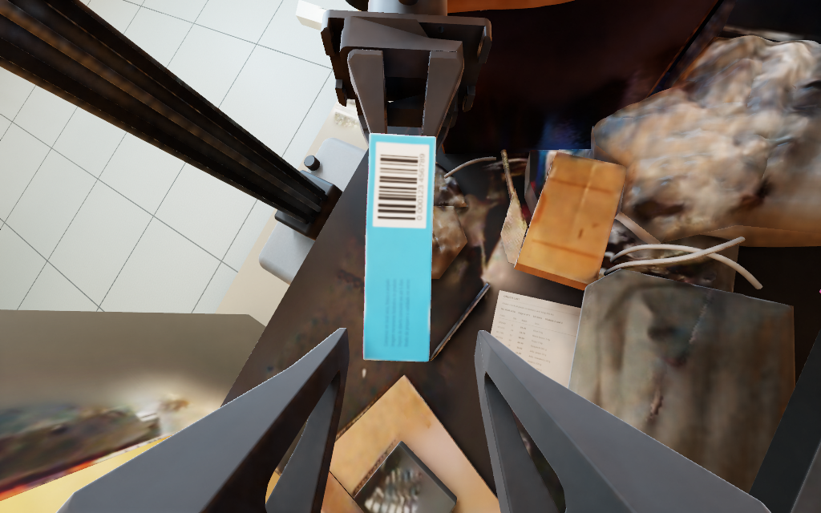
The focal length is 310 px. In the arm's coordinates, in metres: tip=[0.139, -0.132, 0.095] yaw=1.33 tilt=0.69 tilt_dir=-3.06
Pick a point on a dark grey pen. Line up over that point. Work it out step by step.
Dark grey pen: at (442, 345)
Going straight down, the gripper lands at: (415, 341)
Error right in the picture: about -0.043 m, ignoring height (the point only appears right of the landing spot because of the viewpoint)
Error up in the picture: about -0.033 m
Picture right, in the arm's axes = (cos(yaw), sin(yaw)) = (cos(1.33), sin(1.33)) = (0.238, 0.971)
Picture up, in the arm's axes = (-sin(yaw), cos(yaw)) = (-0.971, 0.238)
Move = error right * picture right + error up * picture up = -0.043 * (0.238, 0.971) + (-0.033) * (-0.971, 0.238) = (0.022, -0.050) m
Goal = tip + move = (0.139, -0.132) + (0.022, -0.050) = (0.161, -0.182) m
Distance to move = sqrt(0.022^2 + (-0.050)^2) = 0.055 m
Already lined up (within 0.02 m)? 0.055 >= 0.02, so no
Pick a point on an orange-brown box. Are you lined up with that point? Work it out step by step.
Orange-brown box: at (571, 233)
Going straight down, the gripper lands at: (415, 341)
Error right in the picture: about 0.135 m
Error up in the picture: about 0.118 m
Picture right, in the arm's axes = (cos(yaw), sin(yaw)) = (cos(1.33), sin(1.33)) = (0.238, 0.971)
Picture up, in the arm's axes = (-sin(yaw), cos(yaw)) = (-0.971, 0.238)
Move = error right * picture right + error up * picture up = 0.135 * (0.238, 0.971) + 0.118 * (-0.971, 0.238) = (-0.082, 0.159) m
Goal = tip + move = (0.139, -0.132) + (-0.082, 0.159) = (0.057, 0.027) m
Distance to move = sqrt((-0.082)^2 + 0.159^2) = 0.179 m
Lined up (within 0.02 m)? 0.179 >= 0.02, so no
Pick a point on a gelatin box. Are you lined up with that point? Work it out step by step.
Gelatin box: at (407, 208)
Going straight down, the gripper lands at: (415, 341)
Error right in the picture: about -0.001 m
Error up in the picture: about 0.050 m
Picture right, in the arm's axes = (cos(yaw), sin(yaw)) = (cos(1.33), sin(1.33)) = (0.238, 0.971)
Picture up, in the arm's axes = (-sin(yaw), cos(yaw)) = (-0.971, 0.238)
Move = error right * picture right + error up * picture up = -0.001 * (0.238, 0.971) + 0.050 * (-0.971, 0.238) = (-0.049, 0.011) m
Goal = tip + move = (0.139, -0.132) + (-0.049, 0.011) = (0.090, -0.121) m
Distance to move = sqrt((-0.049)^2 + 0.011^2) = 0.050 m
Lined up (within 0.02 m)? 0.050 >= 0.02, so no
